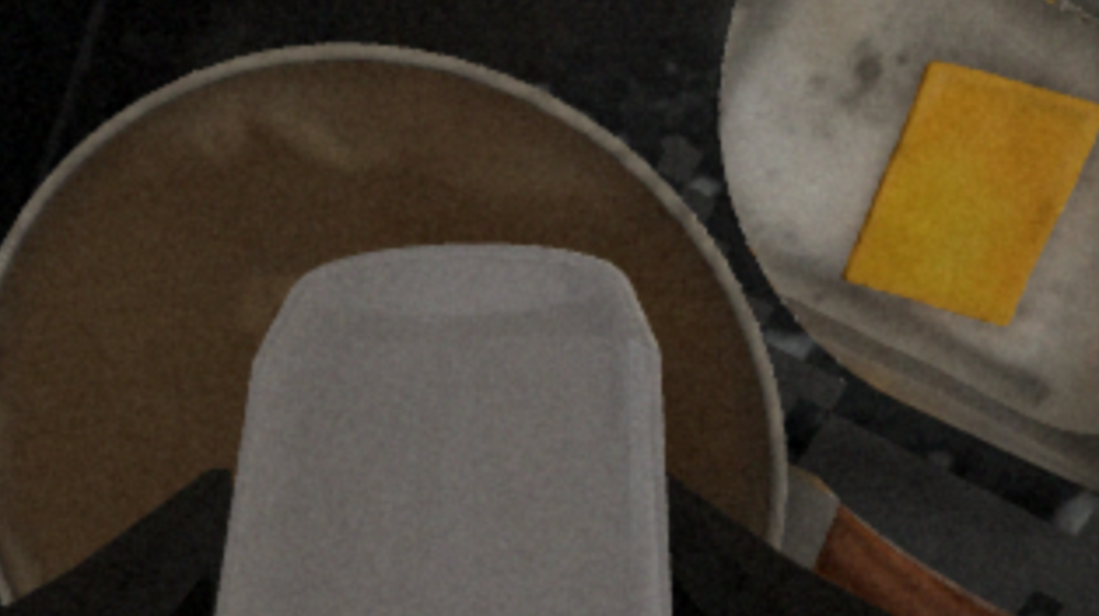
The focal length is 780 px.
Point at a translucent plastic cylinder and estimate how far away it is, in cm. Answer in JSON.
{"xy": [460, 383], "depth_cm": 8.5}
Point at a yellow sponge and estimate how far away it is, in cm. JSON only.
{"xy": [971, 218], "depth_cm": 35.8}
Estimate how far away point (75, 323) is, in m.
0.17
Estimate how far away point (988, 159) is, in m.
0.35
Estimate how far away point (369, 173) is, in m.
0.15
